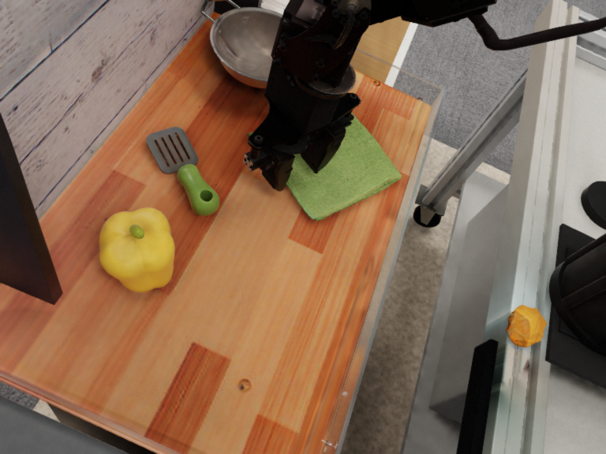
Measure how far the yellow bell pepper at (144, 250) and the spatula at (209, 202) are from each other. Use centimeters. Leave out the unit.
8.2
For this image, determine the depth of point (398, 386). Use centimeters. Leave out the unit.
91.8
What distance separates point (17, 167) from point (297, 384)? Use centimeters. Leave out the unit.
22.3
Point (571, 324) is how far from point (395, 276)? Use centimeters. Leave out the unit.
62.8
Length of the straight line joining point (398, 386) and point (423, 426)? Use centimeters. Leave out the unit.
21.8
